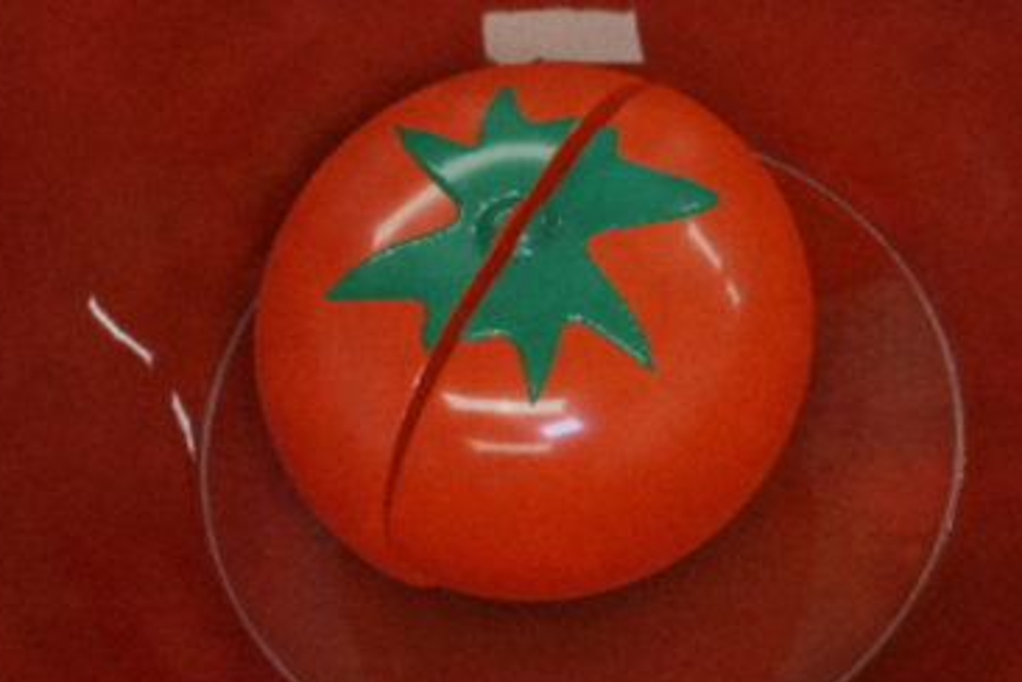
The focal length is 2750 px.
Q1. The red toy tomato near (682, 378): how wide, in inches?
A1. Approx. 1.4 in

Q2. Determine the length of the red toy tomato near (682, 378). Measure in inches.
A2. Approx. 2.1 in

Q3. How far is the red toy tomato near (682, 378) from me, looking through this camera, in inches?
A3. Approx. 10.8 in

